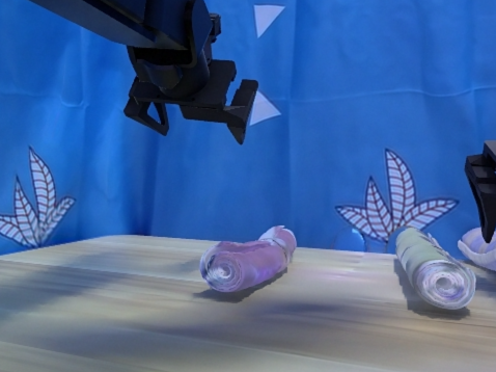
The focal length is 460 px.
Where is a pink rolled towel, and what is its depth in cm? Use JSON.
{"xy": [279, 244], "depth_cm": 48.2}
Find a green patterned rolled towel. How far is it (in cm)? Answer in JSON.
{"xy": [423, 256], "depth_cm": 39.6}
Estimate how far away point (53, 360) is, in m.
0.243
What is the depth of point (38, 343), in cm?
26.7
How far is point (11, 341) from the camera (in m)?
0.269
